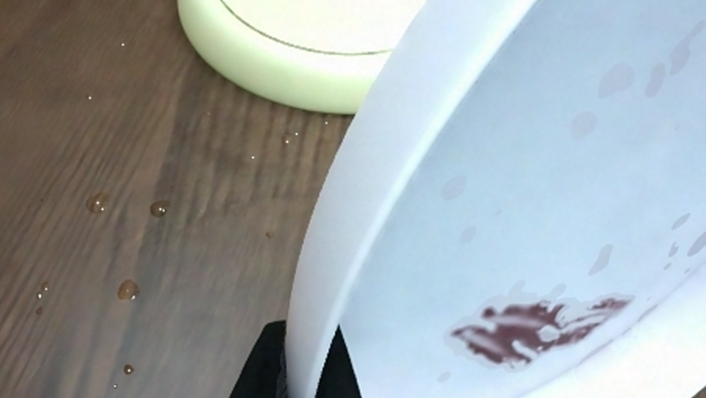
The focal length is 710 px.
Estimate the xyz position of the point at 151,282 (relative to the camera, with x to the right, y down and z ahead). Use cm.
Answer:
(-8.5, 3.5, 29.9)

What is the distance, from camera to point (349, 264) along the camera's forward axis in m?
0.08

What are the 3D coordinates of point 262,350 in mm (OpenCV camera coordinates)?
(-13, 22, 103)

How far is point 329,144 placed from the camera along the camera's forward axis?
13.78 inches

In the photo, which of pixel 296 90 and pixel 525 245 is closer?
pixel 525 245

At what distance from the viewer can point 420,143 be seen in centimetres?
7.0

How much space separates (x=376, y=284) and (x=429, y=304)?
0.02 m

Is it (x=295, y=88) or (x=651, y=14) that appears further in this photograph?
(x=295, y=88)

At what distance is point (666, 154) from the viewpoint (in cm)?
14.5

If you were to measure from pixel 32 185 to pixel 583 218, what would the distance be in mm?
262

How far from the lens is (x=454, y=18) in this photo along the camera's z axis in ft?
0.24

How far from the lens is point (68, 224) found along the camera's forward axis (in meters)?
0.31

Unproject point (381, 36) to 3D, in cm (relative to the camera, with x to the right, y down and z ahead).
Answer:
(1.4, -8.3, 36.5)

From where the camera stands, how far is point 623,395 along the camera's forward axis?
205 millimetres

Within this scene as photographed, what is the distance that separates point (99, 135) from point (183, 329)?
11.3 centimetres

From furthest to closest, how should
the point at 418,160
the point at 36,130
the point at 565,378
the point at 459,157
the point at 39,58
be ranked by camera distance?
the point at 39,58 → the point at 36,130 → the point at 565,378 → the point at 459,157 → the point at 418,160

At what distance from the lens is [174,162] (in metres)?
0.34

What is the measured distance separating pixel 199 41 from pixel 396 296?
0.28 m

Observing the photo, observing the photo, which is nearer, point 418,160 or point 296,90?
point 418,160

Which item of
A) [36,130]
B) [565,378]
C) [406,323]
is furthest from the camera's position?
[36,130]

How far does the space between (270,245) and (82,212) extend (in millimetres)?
85

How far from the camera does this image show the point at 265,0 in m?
0.37
